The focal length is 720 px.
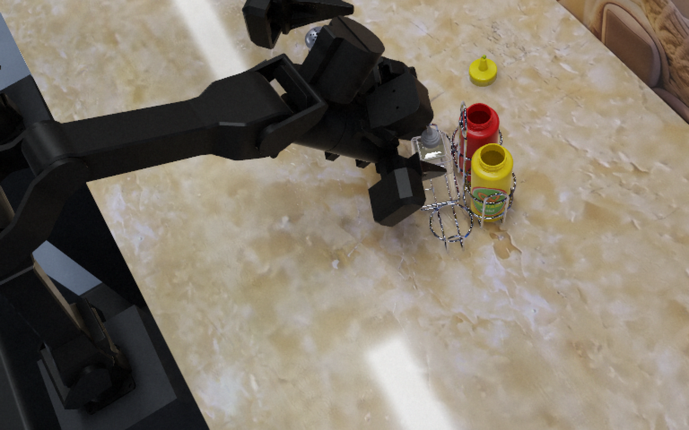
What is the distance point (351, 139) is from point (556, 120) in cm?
35.3

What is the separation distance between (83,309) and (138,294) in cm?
77.0

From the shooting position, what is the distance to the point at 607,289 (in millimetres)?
836

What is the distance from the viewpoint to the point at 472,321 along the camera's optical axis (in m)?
0.845

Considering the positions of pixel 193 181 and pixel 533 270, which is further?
pixel 193 181

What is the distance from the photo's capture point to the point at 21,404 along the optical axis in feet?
3.231

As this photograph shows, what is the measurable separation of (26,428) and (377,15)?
2.493ft

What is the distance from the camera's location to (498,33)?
39.93 inches

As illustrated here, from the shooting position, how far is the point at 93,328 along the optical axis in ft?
2.497

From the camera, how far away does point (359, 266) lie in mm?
896

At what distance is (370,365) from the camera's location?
841mm

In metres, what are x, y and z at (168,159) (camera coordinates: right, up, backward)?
(-0.150, 0.047, -0.612)

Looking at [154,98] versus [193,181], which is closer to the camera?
[193,181]

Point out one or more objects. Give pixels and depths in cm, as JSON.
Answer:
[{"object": "silver wire rack", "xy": [481, 227], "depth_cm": 88.3}]

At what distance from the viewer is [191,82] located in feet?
3.478

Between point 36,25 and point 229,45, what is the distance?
0.337 metres

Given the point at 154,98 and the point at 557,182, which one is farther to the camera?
the point at 154,98

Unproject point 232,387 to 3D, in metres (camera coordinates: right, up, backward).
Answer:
(-0.133, -0.206, -0.855)
